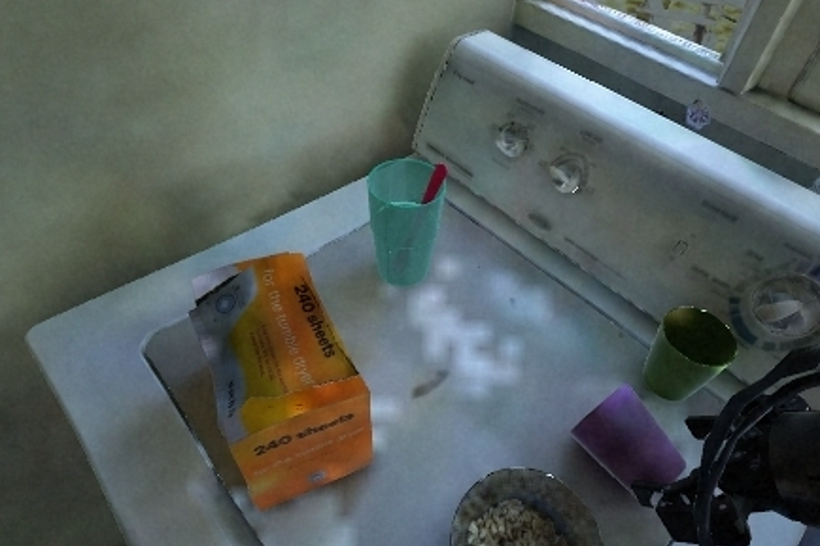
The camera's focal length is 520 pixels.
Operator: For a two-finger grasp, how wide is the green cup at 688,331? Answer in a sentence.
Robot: A grasp on the green cup at 688,331 requires a jaw opening of about 0.070 meters.
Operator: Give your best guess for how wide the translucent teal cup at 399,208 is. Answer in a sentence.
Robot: To fit around the translucent teal cup at 399,208, the fingers should spread 0.078 meters.
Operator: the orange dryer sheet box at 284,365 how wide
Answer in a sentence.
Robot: The orange dryer sheet box at 284,365 is approximately 0.109 meters in width.
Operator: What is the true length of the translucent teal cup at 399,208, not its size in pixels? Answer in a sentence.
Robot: Taking its longest dimension, the translucent teal cup at 399,208 measures about 0.155 meters.
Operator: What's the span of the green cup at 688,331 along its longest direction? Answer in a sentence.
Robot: The physical length of the green cup at 688,331 comes to roughly 0.104 meters.
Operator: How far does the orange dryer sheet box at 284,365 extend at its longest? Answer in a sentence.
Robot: The physical length of the orange dryer sheet box at 284,365 comes to roughly 0.213 meters.
